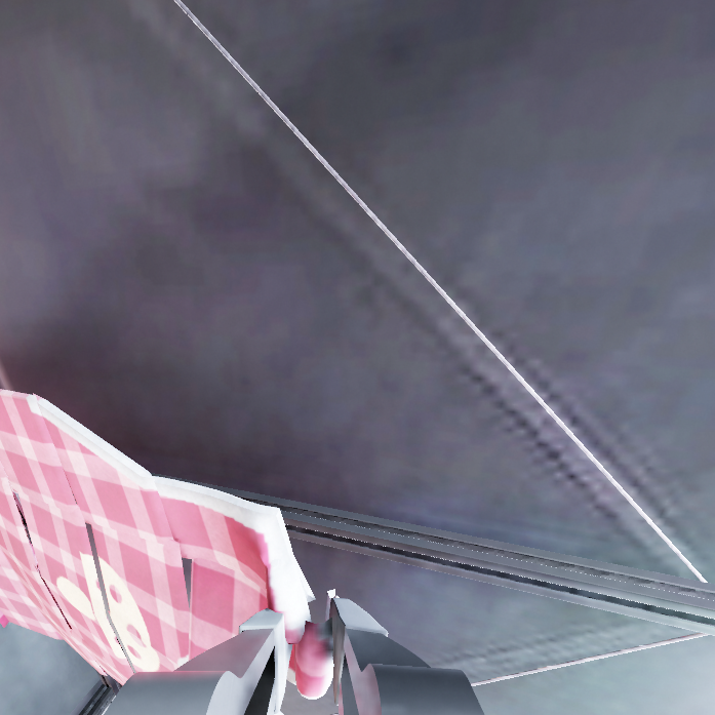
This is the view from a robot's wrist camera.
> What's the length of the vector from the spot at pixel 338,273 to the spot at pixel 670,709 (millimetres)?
397 mm
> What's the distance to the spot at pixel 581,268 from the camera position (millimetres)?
184 mm
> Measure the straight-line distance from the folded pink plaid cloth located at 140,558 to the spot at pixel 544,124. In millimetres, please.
286 mm
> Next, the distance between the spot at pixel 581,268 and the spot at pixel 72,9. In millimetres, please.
309 mm
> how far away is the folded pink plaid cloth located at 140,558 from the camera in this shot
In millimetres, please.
161 mm
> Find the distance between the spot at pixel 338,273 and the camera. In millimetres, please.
210 mm
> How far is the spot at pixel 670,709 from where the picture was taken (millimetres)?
250 mm
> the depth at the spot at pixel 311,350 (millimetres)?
229 mm
